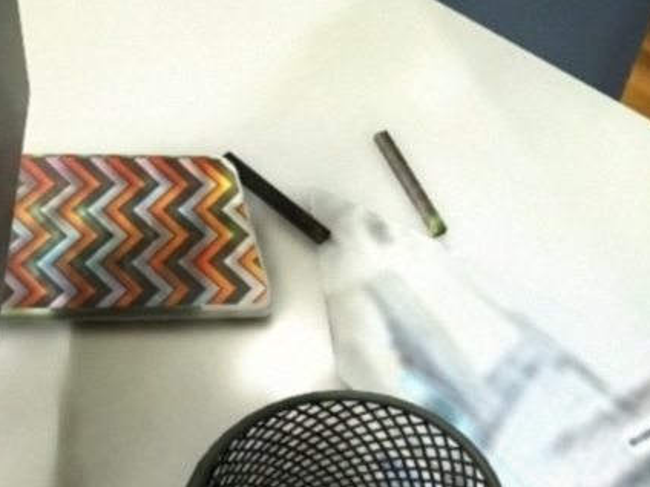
* **the small grey stick @ (387,143) ↔ pixel (446,127) distance:** 39 millimeters
* **dist pixel (186,248) to pixel (238,215):** 30 millimeters
* **the thin black pen @ (261,186) range from camera:** 503 millimeters
* **depth at the small grey stick @ (387,143):** 531 millimeters
* **camera range to pixel (238,215):** 488 millimeters
* **depth at pixel (384,176):** 526 millimeters
* **camera distance difference pixel (336,77) vs pixel (186,248):** 83 millimeters
